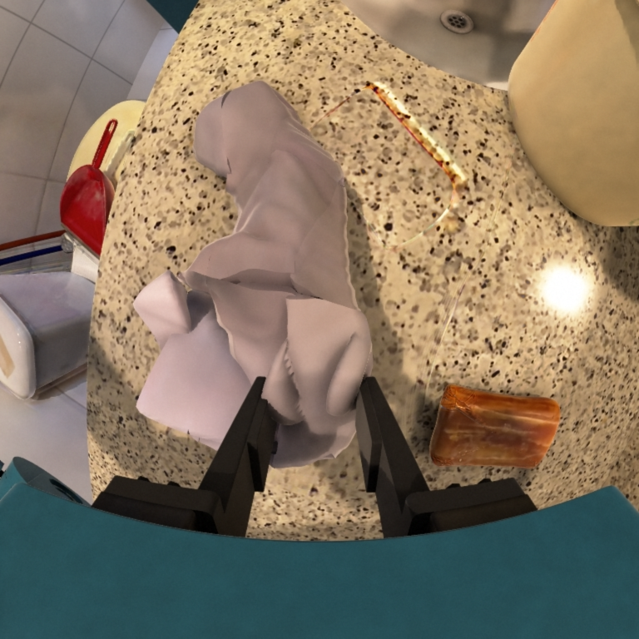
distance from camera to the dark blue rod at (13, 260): 75 centimeters
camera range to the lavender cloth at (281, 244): 12 centimeters
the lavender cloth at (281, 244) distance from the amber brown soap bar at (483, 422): 18 centimeters
